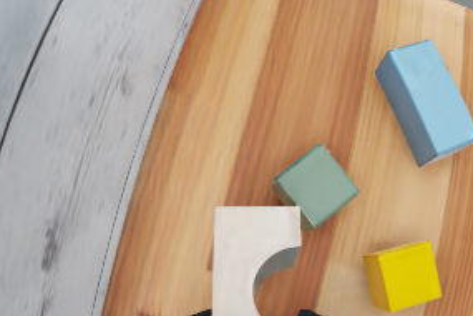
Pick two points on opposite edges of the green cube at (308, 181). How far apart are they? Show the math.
True span ≈ 3.0 cm
Edge pixels: (294, 163), (334, 214)
Apparent span = √((334 - 294)² + (214 - 163)²) = 65 px
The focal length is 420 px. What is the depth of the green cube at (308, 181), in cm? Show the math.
Depth = focal length × true span / apparent span = 420 × 3.0 / 65 = 19.4 cm
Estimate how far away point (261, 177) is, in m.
0.220
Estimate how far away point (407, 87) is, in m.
0.196
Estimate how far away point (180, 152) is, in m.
0.222
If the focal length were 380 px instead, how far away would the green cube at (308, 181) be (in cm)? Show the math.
Depth = focal length × true span / apparent span = 380 × 3.0 / 65 = 17.5 cm
